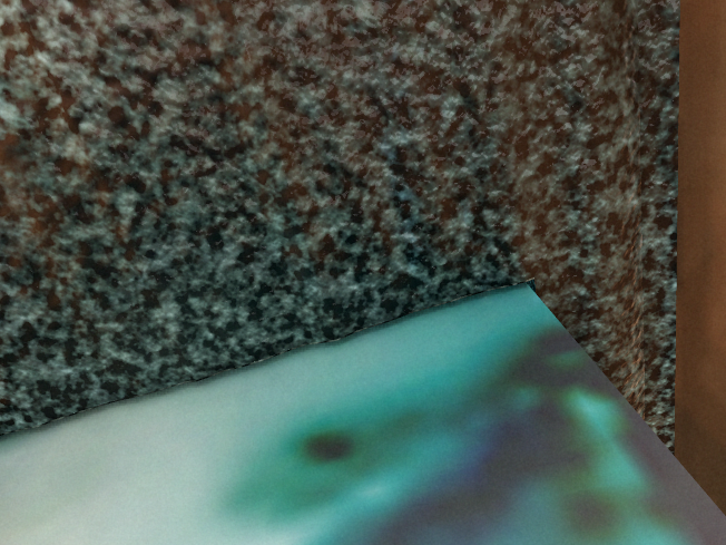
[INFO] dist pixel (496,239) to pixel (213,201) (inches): 2
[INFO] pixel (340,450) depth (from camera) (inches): 3
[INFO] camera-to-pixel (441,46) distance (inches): 3
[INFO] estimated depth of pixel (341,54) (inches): 3
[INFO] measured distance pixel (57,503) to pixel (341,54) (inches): 3
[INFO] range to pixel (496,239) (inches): 4
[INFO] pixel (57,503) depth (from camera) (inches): 3
